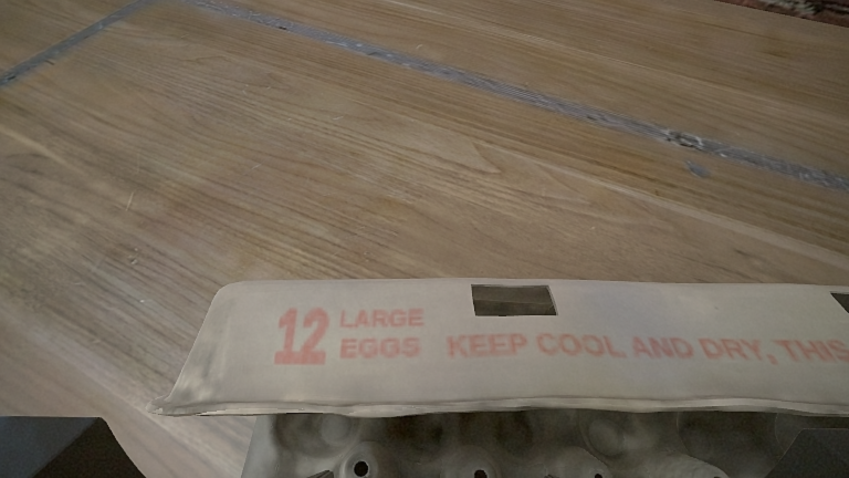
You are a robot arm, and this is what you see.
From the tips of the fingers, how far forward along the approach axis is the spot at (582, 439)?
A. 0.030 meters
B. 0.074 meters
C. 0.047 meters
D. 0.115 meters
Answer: C
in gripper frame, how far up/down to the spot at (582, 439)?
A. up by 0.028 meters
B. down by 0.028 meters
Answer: B
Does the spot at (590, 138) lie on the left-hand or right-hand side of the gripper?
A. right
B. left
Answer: A
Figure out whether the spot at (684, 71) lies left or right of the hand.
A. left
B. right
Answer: B
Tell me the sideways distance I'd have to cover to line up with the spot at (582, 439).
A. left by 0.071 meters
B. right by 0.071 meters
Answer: B
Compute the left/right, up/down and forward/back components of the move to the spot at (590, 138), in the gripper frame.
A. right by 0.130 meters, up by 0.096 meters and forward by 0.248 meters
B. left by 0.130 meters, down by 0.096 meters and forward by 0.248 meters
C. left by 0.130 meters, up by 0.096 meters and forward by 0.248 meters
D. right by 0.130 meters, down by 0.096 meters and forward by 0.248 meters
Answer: A
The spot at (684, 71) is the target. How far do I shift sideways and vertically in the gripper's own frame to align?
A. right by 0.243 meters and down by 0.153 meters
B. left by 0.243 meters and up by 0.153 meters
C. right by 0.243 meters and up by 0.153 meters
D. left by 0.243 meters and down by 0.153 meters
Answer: C
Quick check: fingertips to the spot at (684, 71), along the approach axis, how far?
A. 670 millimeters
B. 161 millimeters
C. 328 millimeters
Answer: C
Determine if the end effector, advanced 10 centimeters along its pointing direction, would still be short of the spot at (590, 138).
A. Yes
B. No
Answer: A
